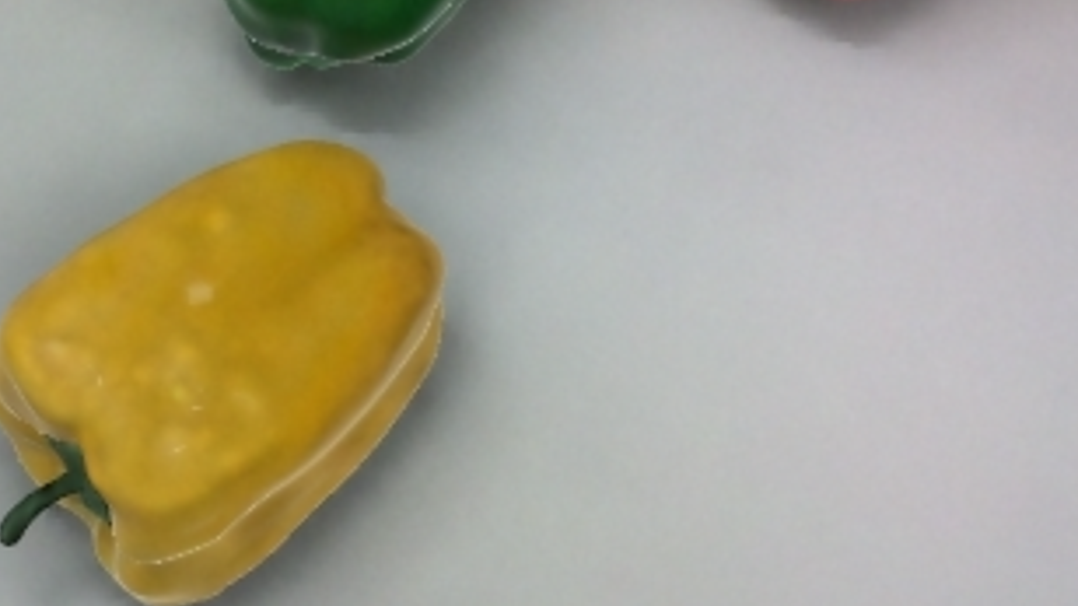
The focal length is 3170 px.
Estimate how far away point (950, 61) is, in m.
0.640
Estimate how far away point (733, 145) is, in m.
0.646
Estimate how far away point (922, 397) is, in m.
0.631
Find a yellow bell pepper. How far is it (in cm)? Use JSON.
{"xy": [246, 359], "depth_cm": 59.7}
